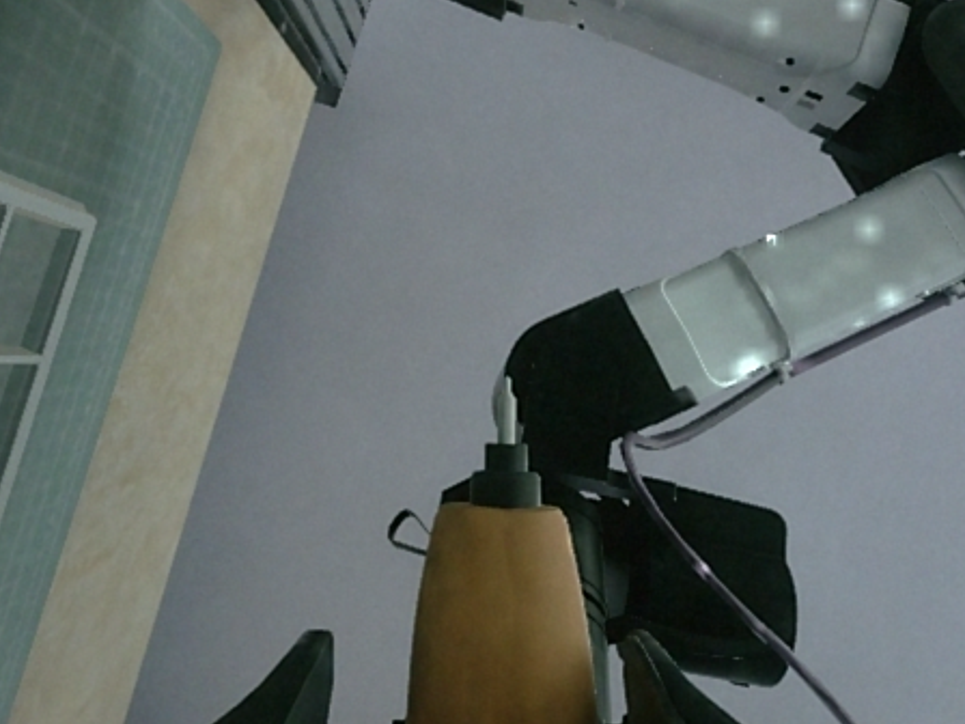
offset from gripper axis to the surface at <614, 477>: 5.6 cm right and 1.8 cm up
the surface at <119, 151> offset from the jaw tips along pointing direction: 19.7 cm
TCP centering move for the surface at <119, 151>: 17.7 cm left and 16.2 cm up
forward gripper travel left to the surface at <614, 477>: 12.8 cm
